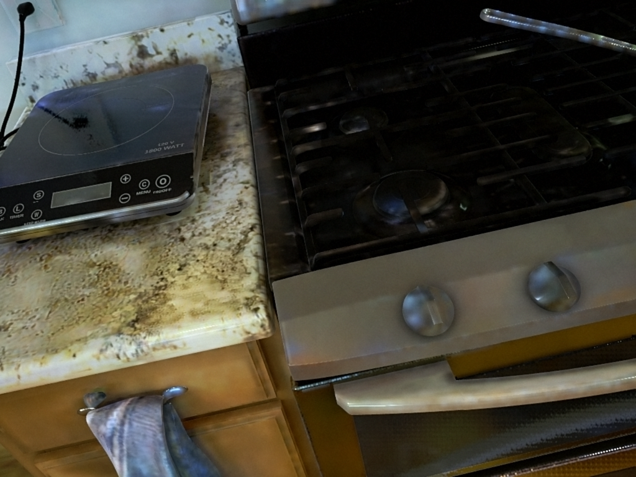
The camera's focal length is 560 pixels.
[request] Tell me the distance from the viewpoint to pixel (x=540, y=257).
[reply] 54.1cm
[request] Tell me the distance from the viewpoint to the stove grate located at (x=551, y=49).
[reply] 84.5cm
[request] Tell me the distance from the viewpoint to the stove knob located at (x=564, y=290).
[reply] 49.2cm
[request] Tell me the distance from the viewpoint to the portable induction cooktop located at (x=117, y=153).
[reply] 73.0cm
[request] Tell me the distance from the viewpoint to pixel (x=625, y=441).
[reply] 74.6cm
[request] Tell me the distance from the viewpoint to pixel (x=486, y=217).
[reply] 57.5cm
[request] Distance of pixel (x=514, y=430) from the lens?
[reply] 67.5cm
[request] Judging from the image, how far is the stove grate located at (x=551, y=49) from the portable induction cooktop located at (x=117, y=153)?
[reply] 64.9cm
